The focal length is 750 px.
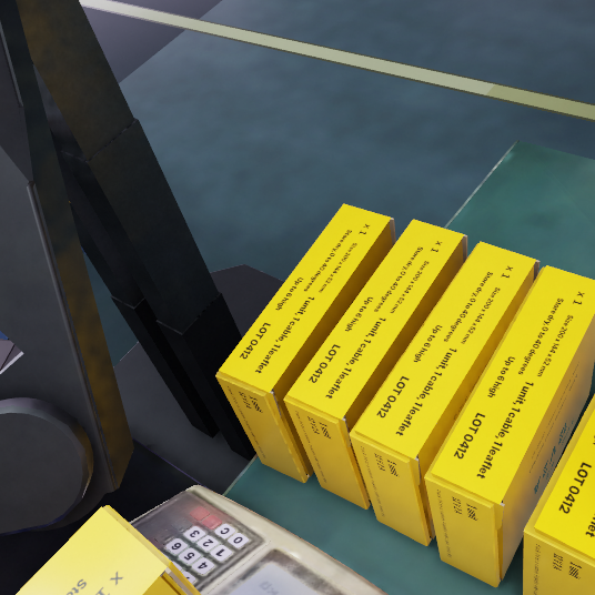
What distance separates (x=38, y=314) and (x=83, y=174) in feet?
1.277

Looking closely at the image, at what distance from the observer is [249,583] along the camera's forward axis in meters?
0.508

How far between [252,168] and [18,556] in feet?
5.344

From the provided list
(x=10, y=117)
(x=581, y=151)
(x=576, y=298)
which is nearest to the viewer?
(x=10, y=117)

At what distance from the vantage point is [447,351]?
21.60 inches

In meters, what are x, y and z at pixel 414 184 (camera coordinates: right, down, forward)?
(0.304, -0.292, 1.954)

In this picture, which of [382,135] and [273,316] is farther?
[382,135]

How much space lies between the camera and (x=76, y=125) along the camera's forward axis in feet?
2.459

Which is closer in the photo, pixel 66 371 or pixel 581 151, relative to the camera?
pixel 66 371

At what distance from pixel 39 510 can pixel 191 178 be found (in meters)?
1.798

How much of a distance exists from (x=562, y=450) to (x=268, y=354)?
26.4cm

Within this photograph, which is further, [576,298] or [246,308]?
[246,308]

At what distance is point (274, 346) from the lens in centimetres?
58.8

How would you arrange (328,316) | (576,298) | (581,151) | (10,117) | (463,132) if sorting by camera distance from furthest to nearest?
(463,132) > (581,151) > (328,316) > (576,298) > (10,117)

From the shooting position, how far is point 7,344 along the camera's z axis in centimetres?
78.9

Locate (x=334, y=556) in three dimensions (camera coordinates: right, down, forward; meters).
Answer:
(0.031, 0.215, 0.621)

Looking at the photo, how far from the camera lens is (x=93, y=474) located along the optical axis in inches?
18.49

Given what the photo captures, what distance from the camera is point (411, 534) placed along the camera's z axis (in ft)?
1.992

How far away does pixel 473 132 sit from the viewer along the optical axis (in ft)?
6.683

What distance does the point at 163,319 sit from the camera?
0.987 meters

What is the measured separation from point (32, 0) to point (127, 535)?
518 millimetres

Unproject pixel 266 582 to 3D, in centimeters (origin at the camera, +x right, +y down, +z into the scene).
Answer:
(-2.1, 19.4, 51.0)

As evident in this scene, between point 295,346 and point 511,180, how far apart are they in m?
0.411
